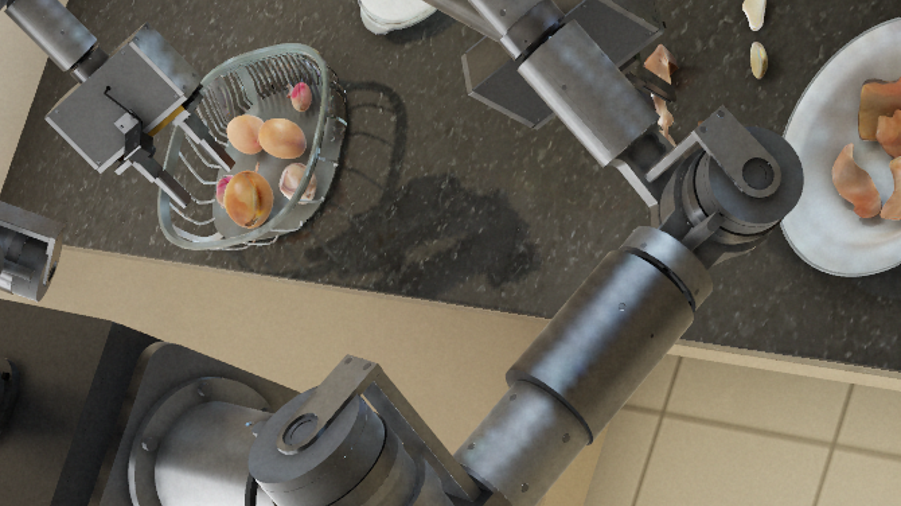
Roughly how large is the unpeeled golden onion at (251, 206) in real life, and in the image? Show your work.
True size ~ 5.8 cm
Opposite edges: (236, 175), (261, 224)
Apparent size = sqrt((261 - 236)**2 + (224 - 175)**2) = 55 px
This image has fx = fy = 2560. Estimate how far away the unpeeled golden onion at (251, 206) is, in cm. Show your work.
Depth = focal length * true size / apparent size = 2560 * 5.8 / 55 = 270.0 cm
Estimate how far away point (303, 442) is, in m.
1.753
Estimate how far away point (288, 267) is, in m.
2.683
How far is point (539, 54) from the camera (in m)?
1.976
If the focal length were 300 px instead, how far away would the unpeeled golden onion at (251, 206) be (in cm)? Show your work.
Depth = focal length * true size / apparent size = 300 * 5.8 / 55 = 31.6 cm
